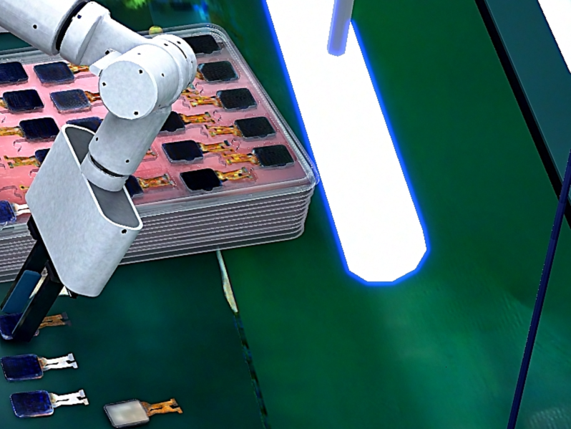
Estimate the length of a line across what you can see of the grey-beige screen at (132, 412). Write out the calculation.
Actual span ≈ 7.2 cm
Edges: (108, 417), (177, 404)
Apparent span = √((177 - 108)² + (417 - 404)²) = 70 px
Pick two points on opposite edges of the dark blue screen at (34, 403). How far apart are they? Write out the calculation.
Actual span ≈ 6.4 cm
Edges: (12, 406), (77, 398)
Apparent span = √((77 - 12)² + (406 - 398)²) = 65 px
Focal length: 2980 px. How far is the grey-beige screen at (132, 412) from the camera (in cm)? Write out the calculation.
Depth = focal length · actual span / apparent span = 2980 · 7.2 / 70 = 306.5 cm
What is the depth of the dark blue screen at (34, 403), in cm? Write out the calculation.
Depth = focal length · actual span / apparent span = 2980 · 6.4 / 65 = 293.4 cm
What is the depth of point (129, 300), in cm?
304.9
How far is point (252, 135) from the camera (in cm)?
317.2
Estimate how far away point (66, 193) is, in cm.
289.1
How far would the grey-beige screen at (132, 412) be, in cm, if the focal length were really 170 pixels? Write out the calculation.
Depth = focal length · actual span / apparent span = 170 · 7.2 / 70 = 17.5 cm
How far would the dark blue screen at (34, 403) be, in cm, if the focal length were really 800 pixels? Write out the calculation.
Depth = focal length · actual span / apparent span = 800 · 6.4 / 65 = 78.8 cm
